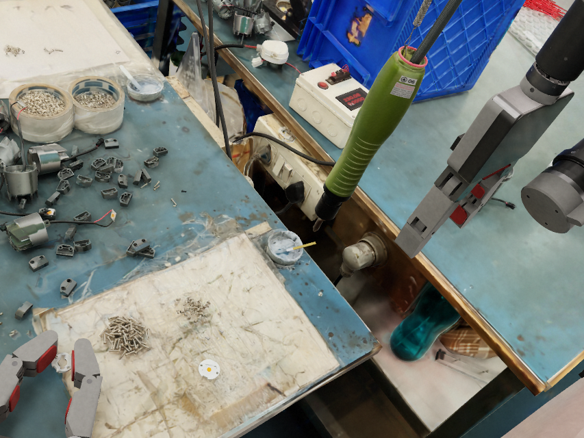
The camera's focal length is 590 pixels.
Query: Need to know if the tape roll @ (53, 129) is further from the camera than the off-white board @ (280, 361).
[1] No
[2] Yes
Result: 2
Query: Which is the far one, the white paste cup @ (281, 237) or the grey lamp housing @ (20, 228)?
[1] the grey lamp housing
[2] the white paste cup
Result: 2
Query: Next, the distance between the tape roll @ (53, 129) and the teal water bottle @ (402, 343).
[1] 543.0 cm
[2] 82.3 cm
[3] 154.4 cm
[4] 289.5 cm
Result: 2
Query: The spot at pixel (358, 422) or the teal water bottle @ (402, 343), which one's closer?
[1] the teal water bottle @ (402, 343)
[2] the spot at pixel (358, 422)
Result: 1
